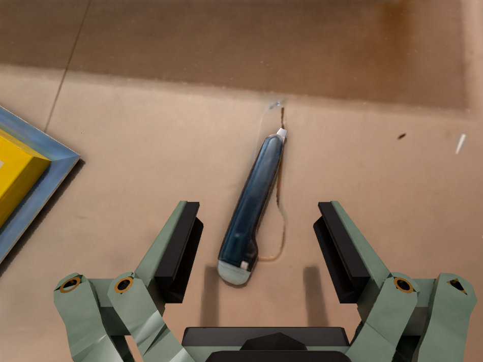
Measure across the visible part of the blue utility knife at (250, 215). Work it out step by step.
Physical size: about 14.8 cm
Endpoints: (228, 282), (279, 129)
Size in pixels = sqrt((279 - 228)^2 + (282 - 129)^2) = 161 px
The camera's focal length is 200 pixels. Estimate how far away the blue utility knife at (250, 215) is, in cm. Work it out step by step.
Distance = focal length * physical size / size in pixels = 200 * 14.8 / 161 = 18.4 cm
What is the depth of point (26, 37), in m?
0.223
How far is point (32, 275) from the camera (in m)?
0.182
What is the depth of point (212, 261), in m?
0.184
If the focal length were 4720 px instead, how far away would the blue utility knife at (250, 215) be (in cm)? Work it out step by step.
Distance = focal length * physical size / size in pixels = 4720 * 14.8 / 161 = 433.9 cm
